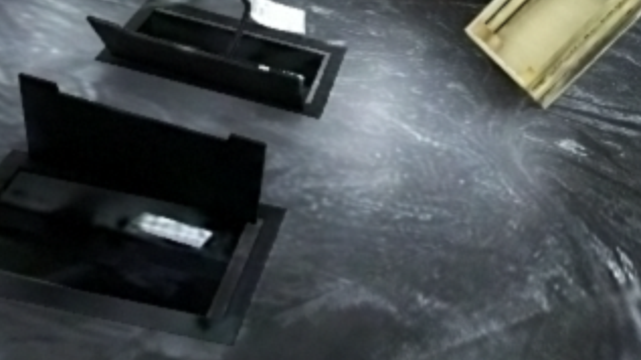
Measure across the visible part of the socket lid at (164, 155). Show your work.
True size ≈ 19.1 cm
Endpoints: (24, 116), (261, 183)
Size in pixels = sqrt((261 - 24)^2 + (183 - 116)^2) = 246 px
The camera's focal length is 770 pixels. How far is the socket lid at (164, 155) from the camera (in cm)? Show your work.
Depth = focal length * true size / size in pixels = 770 * 19.1 / 246 = 59.8 cm
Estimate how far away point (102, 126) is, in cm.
58.7
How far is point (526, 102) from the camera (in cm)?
84.2
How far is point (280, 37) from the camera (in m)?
0.840
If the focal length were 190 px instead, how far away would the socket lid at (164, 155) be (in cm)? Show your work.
Depth = focal length * true size / size in pixels = 190 * 19.1 / 246 = 14.8 cm
